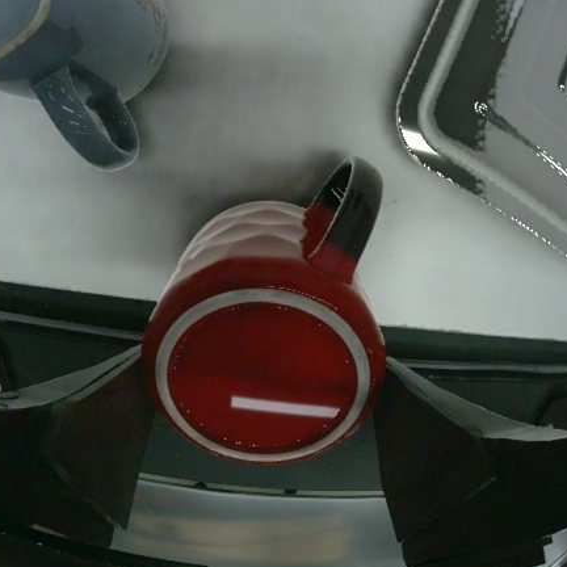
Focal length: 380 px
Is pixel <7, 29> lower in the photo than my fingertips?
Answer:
No.
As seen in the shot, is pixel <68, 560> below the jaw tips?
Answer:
Yes.
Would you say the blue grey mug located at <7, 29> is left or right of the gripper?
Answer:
Left.
